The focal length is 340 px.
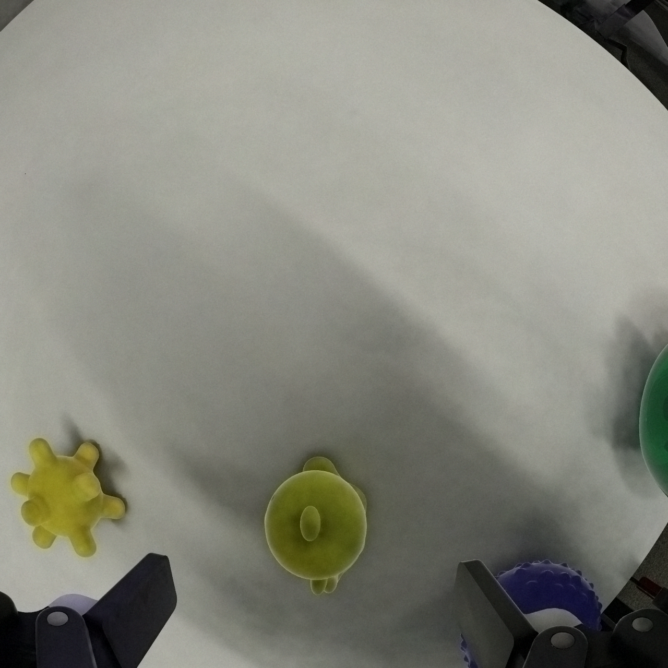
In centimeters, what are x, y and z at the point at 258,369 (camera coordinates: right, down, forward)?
(-4.0, 1.9, 17.8)

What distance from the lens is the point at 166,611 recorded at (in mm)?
69

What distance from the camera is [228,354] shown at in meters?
0.18

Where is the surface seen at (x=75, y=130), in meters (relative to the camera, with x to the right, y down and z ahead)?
(-0.219, -0.172, 0.194)

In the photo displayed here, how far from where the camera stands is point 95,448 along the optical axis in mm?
168

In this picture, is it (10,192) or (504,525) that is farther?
(10,192)

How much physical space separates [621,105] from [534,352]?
0.957 feet

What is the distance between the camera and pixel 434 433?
17.5cm

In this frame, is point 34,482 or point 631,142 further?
point 631,142

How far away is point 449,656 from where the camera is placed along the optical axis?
0.16 m

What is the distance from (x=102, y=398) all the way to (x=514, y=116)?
0.34m

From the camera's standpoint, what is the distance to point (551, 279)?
18.2cm

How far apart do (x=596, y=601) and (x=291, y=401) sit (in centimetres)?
21.3

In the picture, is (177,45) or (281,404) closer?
(281,404)

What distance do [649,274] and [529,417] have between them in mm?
161

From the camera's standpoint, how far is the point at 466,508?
0.17m

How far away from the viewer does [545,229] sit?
7.28 inches

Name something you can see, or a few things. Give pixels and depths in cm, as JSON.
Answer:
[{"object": "yellow spiky toy", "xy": [76, 491], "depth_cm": 13.0}]
